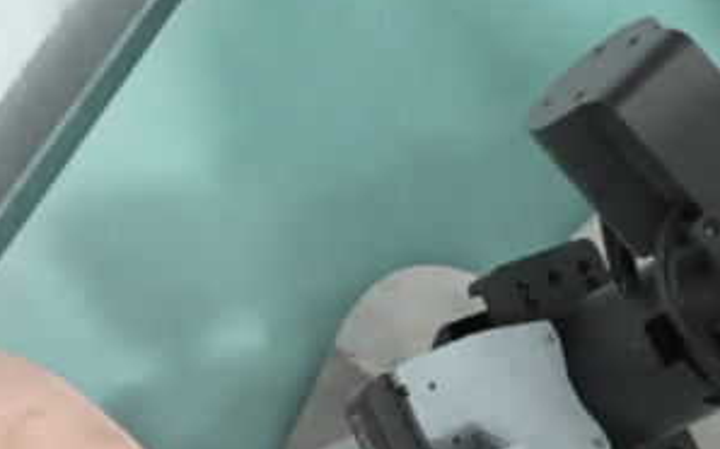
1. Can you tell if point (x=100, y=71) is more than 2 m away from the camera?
No.
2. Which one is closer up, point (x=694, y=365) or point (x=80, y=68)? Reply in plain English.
Point (x=694, y=365) sits closer.
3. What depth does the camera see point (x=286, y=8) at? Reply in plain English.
Its depth is about 1.23 m.
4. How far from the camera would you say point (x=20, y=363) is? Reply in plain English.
It's about 1.06 m away.
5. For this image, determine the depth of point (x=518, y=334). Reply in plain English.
I'd estimate 1.01 m.
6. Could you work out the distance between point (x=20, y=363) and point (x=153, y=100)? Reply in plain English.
approx 0.19 m
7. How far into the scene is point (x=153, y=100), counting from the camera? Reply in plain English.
Its depth is about 1.22 m.
